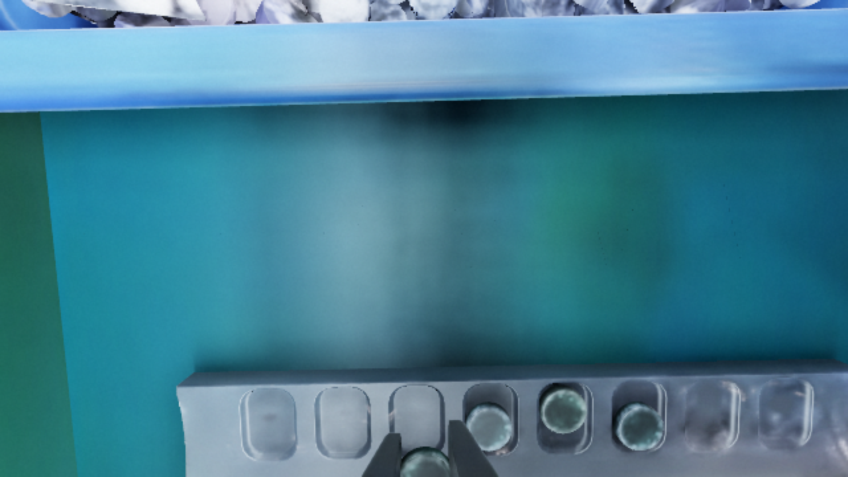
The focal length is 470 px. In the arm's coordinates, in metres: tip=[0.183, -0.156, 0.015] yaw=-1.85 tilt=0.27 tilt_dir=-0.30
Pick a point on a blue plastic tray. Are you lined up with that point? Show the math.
Blue plastic tray: pixel (634, 47)
Spot straight below the gripper: (424, 405)
Offset right in the picture ≈ 0.045 m
Offset up in the picture ≈ 0.087 m
Picture right, in the arm's axes = (cos(yaw), sin(yaw)) = (cos(-1.85), sin(-1.85)) = (-0.276, -0.961)
Picture up, in the arm's axes = (-sin(yaw), cos(yaw)) = (0.961, -0.276)
Move = offset right × picture right + offset up × picture up = 0.045 × (-0.276, -0.961) + 0.087 × (0.961, -0.276) = (0.071, -0.067) m
Goal = tip + move = (0.183, -0.156) + (0.071, -0.067) = (0.254, -0.223) m
Length of the move = √(0.071² + (-0.067)²) = 0.098 m
Lined up (within 0.02 m)? 0.098 ≥ 0.02, so no
